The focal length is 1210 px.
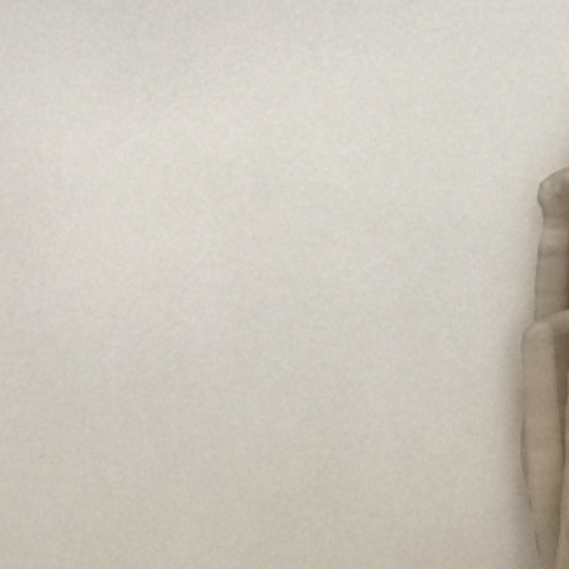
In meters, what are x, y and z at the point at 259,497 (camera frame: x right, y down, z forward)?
(-0.005, 0.046, 0.271)

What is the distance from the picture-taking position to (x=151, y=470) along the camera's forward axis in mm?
290

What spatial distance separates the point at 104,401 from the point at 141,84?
93 millimetres

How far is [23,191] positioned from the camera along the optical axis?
355 millimetres

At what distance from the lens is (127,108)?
34.4 cm

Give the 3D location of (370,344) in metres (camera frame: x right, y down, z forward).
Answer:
(0.019, 0.013, 0.269)

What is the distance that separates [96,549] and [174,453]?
0.091 ft

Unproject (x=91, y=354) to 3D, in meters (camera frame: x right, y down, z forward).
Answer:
(-0.048, 0.017, 0.315)

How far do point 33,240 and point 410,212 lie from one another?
11.9cm

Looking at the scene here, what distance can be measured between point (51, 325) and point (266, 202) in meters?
0.07

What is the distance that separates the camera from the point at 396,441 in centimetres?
25.6

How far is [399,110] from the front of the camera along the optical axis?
289 mm

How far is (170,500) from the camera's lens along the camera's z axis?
0.931 feet

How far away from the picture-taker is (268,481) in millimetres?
271

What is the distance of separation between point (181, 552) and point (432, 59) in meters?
0.13

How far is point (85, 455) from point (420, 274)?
9.5 cm

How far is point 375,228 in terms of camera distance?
0.918ft

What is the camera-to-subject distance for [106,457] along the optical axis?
0.30 meters
